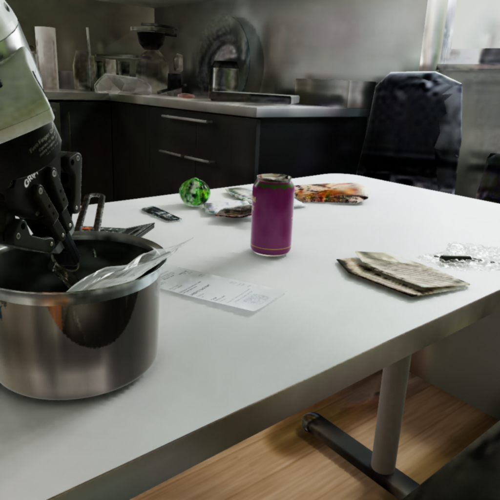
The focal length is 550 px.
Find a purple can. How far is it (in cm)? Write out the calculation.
Location: (266, 219)
Opposite edges: (270, 256), (274, 173)
Size in pixels = √((274 − 270)² + (256 − 173)²) = 83 px
True size ≈ 13.3 cm
Depth = focal length × true size ÷ size in pixels = 550 × 13.3 ÷ 83 = 88.1 cm
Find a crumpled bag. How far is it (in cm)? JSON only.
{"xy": [347, 192], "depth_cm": 127.2}
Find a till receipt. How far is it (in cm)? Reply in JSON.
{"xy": [244, 296], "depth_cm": 70.4}
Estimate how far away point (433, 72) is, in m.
1.900
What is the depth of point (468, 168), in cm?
215.6
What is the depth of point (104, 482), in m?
0.390
